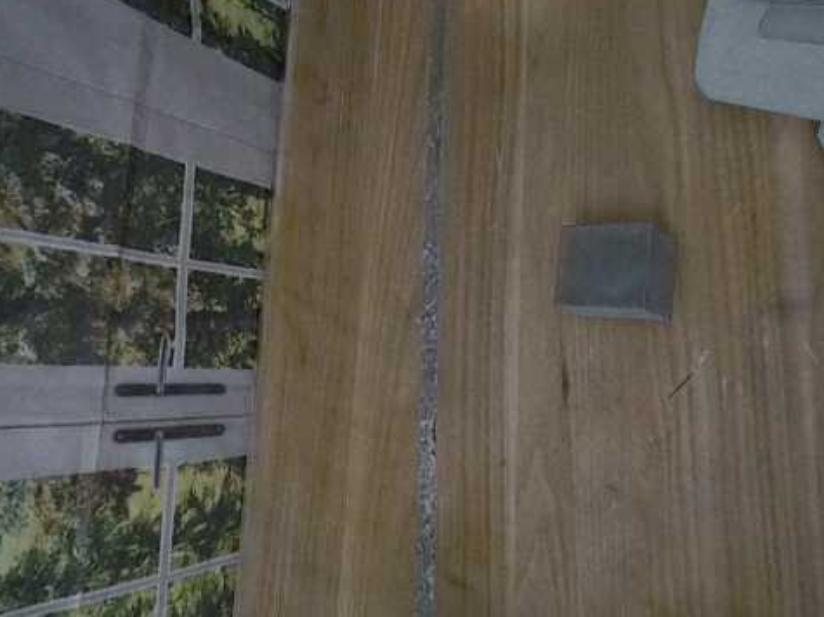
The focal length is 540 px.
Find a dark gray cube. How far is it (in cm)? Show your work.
Position in the image: (628, 255)
Edges: (556, 264), (676, 271)
Apparent span = √((676 - 556)² + (271 - 264)²) = 120 px
True span ≈ 7.4 cm
Distance = focal length × true span / apparent span = 540 × 7.4 / 120 = 33.3 cm
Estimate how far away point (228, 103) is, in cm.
67.0
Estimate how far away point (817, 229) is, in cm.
30.5
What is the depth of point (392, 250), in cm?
53.2
